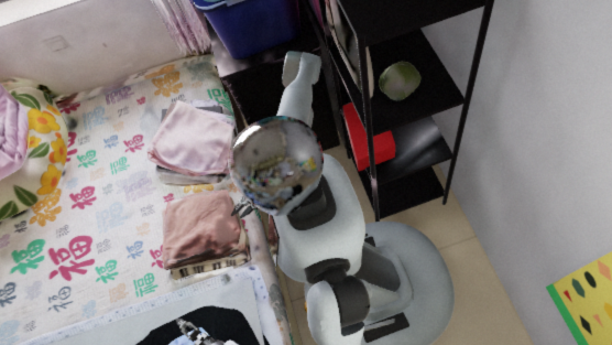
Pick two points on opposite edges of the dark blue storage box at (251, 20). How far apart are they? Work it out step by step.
Real size ~ 34.6 cm
Edge pixels: (208, 20), (299, 20)
Size in the image = 299 - 208 = 91 px
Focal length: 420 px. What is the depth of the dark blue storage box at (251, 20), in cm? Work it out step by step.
Depth = focal length * real size / size in the image = 420 * 34.6 / 91 = 159.7 cm
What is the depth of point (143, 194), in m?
1.85
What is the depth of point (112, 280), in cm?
168.0
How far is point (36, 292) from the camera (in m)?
1.71
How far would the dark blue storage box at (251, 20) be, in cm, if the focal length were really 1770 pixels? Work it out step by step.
Depth = focal length * real size / size in the image = 1770 * 34.6 / 91 = 673.0 cm
